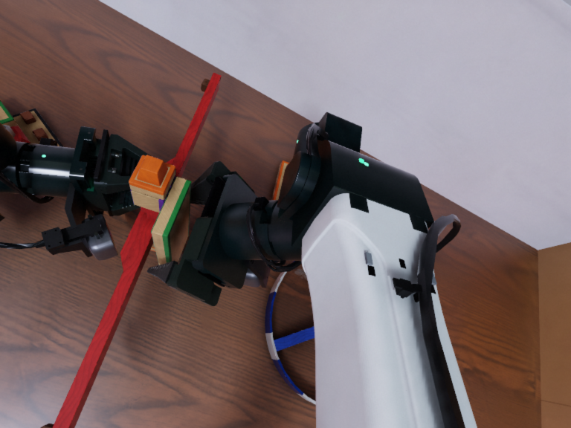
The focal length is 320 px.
Comparing the flywheel @ (286, 339) with the orange wooden block @ (156, 178), the nearer to the camera is the orange wooden block.
The distance from the camera to the plank @ (131, 252) is 33.8 centimeters.
From the surface at (21, 178) to the orange wooden block @ (156, 178) it is 16.8 centimeters.
From the lens, the surface at (507, 300) is about 68.3 centimeters away.
Along the camera's viewing axis, the surface at (302, 357) is 49.8 centimeters out.
